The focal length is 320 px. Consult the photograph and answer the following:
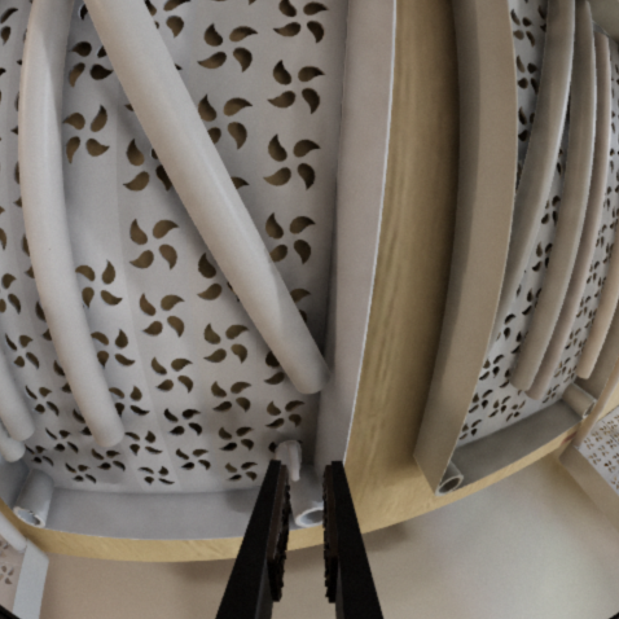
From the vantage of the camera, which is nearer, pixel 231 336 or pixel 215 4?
pixel 215 4

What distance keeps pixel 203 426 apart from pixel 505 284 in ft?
0.539

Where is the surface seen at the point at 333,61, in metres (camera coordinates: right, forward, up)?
(0.008, 0.094, 0.091)

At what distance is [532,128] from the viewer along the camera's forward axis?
4.62 inches

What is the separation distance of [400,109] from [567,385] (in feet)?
0.945

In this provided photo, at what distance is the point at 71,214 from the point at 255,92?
0.262 feet

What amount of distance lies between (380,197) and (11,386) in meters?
0.175

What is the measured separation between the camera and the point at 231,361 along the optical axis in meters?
0.136

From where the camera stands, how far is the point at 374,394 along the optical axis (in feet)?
0.563

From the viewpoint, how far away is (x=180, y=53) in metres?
0.081

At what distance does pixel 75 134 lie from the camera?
3.25 inches

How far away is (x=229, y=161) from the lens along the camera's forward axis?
0.337 ft

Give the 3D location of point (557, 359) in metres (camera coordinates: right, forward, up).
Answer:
(0.174, 0.179, -0.035)

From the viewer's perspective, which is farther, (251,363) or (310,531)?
(310,531)

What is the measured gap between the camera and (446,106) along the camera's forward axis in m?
0.114

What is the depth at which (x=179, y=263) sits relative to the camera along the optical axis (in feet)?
0.372

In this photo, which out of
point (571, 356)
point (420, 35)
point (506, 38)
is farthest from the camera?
point (571, 356)

